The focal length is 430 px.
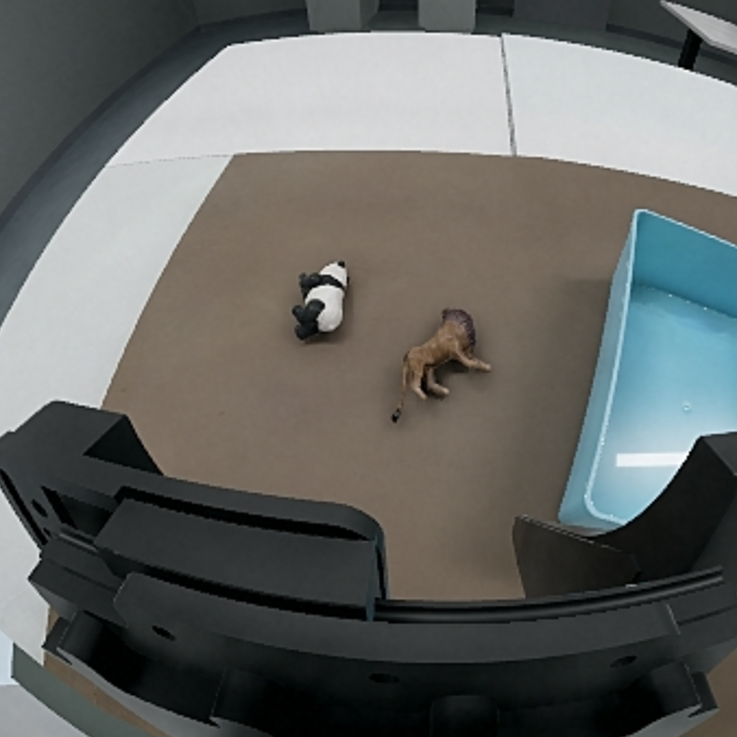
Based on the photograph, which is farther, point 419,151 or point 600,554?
point 419,151

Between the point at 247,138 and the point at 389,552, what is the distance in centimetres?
69.7

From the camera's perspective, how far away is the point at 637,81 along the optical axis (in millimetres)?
672

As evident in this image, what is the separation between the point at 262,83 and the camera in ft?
2.60

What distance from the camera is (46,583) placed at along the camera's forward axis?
0.04 meters

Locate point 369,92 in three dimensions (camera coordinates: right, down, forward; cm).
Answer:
(-1.6, -53.2, 70.9)

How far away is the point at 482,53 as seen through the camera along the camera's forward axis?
0.78m

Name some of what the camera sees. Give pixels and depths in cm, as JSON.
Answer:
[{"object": "brown lion toy", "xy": [454, 341], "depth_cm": 39.2}]

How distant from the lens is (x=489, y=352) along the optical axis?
1.380 feet

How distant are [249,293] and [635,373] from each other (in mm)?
445

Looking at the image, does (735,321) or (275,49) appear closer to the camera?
(735,321)

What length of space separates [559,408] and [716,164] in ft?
2.00

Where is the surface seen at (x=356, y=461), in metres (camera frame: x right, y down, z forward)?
(-0.012, 0.085, 0.388)

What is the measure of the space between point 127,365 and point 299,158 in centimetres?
40.5

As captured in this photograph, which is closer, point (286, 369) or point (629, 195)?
point (286, 369)

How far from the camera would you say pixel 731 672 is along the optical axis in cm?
22.4

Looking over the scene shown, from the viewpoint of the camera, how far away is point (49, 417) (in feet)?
0.18

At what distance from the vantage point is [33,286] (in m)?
0.58
